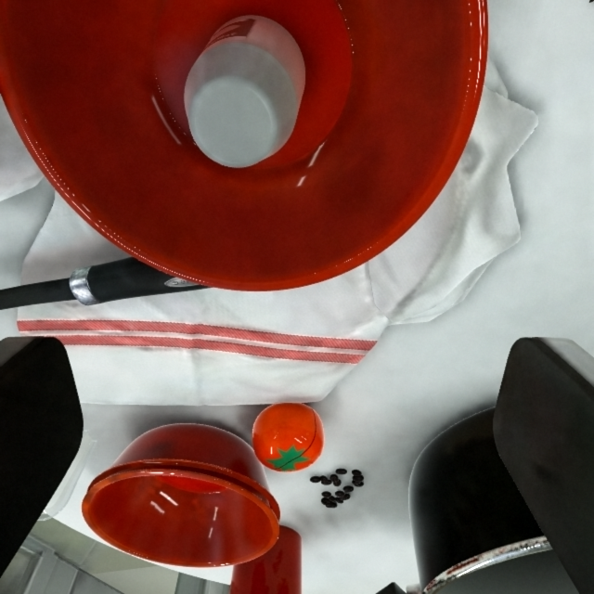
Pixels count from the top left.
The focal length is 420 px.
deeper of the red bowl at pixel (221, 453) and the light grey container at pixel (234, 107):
The red bowl
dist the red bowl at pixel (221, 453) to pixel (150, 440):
5.9cm
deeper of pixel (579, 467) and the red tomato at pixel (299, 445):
The red tomato at pixel (299, 445)
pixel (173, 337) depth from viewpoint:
29.8cm
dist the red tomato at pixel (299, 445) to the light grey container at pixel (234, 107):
25.9cm
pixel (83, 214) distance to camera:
17.3cm
